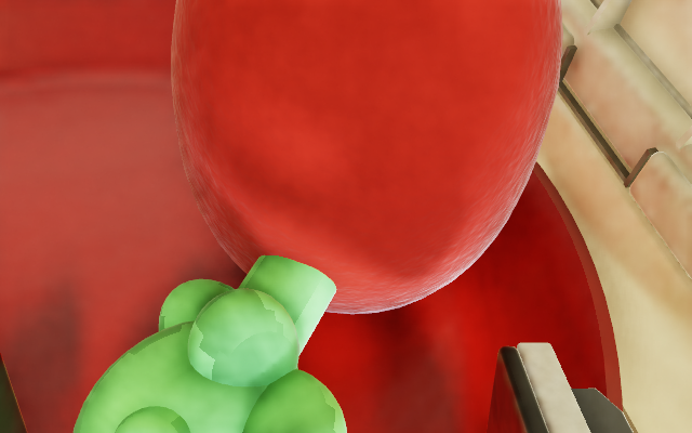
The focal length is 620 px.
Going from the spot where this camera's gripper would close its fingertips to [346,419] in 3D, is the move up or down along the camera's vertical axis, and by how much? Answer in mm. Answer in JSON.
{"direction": "down", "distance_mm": 23}

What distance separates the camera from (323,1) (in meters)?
0.081

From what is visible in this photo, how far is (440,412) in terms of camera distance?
143 mm

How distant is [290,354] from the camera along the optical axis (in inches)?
3.83

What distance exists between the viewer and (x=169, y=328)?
0.335 feet

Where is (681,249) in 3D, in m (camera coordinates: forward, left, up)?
(0.127, -0.069, -0.007)

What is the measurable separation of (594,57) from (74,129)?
147 millimetres

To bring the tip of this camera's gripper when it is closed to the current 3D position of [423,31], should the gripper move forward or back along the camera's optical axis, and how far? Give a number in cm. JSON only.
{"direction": "back", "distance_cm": 1.8}

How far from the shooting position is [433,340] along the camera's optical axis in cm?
15.3

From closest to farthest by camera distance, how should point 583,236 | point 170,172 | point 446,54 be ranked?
point 446,54
point 583,236
point 170,172

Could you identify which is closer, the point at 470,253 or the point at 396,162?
the point at 396,162

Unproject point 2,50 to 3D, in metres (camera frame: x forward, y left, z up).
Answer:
(0.194, 0.108, 0.052)

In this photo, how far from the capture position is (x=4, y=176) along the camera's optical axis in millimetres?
174

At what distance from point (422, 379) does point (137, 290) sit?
74 mm

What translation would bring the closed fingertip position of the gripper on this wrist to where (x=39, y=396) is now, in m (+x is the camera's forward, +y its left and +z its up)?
(0.039, 0.055, -0.018)

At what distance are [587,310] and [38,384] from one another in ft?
0.414

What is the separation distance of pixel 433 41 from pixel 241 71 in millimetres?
27

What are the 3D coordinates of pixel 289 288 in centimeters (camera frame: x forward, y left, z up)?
(10.8, 1.0, -1.3)

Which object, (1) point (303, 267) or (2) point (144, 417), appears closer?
(2) point (144, 417)

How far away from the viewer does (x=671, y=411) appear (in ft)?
0.450

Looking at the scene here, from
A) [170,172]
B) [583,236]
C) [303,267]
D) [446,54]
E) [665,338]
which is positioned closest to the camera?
[446,54]

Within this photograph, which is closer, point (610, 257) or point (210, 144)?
point (210, 144)

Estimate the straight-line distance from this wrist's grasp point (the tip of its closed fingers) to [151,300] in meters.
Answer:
0.065

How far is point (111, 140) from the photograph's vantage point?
184 mm

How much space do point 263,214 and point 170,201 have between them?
7.7cm

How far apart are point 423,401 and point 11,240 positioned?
0.373 ft

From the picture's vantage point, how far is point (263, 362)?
0.304 ft
